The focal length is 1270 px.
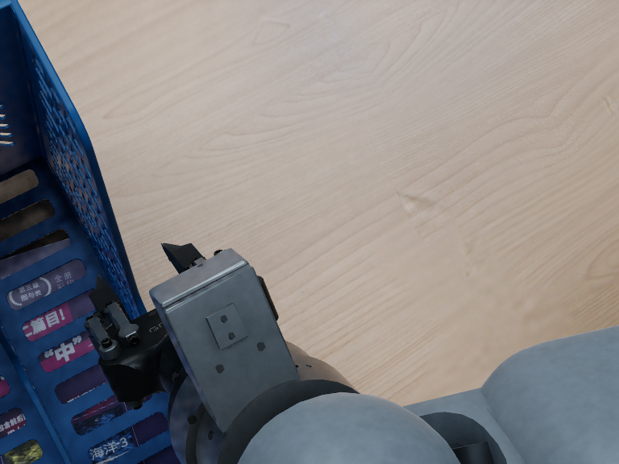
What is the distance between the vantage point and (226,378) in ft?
1.65

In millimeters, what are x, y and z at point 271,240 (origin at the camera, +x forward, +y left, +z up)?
(917, 28, -6)

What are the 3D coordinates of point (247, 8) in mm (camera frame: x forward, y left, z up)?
(955, 46, 168)

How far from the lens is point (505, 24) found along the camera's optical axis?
98.3 centimetres

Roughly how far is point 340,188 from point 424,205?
64mm

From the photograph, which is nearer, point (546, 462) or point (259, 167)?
point (546, 462)

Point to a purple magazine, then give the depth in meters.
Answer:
(139,436), 0.864 meters

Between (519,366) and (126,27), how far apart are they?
1.721ft

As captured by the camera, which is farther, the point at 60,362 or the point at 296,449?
the point at 60,362

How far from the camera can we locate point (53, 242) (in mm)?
894

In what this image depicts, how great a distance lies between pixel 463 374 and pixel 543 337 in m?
0.07

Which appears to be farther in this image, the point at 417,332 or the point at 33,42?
the point at 417,332

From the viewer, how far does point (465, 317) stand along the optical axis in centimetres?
92.5

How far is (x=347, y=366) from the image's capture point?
905 mm

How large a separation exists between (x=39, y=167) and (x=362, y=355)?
0.26 m

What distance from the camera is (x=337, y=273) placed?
91.9 cm

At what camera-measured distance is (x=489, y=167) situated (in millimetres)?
954

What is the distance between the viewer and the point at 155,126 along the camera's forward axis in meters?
0.92
